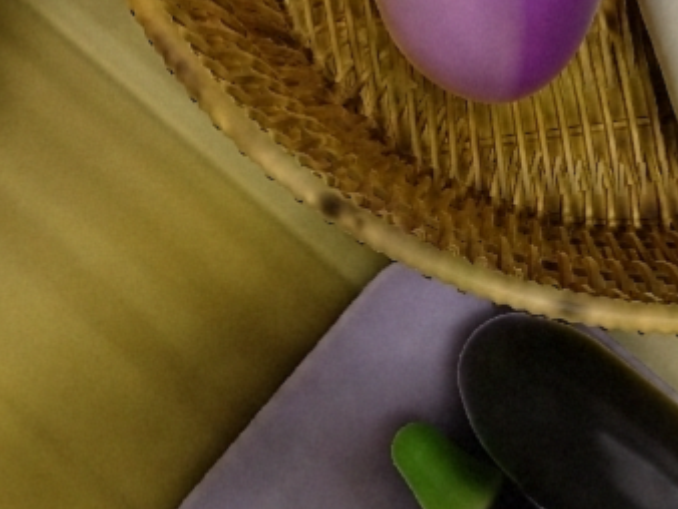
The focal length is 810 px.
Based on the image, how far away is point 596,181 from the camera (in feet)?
0.691

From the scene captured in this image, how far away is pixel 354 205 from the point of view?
0.147m

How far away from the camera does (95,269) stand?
0.823 feet

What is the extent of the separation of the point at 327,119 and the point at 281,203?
0.153 feet

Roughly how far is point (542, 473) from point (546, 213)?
0.225 ft

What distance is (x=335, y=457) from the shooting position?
0.233 metres

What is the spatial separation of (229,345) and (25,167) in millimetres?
80

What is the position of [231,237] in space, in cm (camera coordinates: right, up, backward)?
(-3.0, 0.6, -24.4)

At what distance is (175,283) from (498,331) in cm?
9.8

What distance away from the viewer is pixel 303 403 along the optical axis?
22.9 centimetres

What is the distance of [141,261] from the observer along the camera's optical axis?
24.8 cm

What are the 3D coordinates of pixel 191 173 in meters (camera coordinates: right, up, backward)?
(-0.042, 0.024, -0.246)

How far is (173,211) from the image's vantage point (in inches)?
9.72

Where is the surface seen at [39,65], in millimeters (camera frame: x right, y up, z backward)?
(-87, 57, -256)

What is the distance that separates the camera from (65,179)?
0.253 metres

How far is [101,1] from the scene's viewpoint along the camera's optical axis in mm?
253
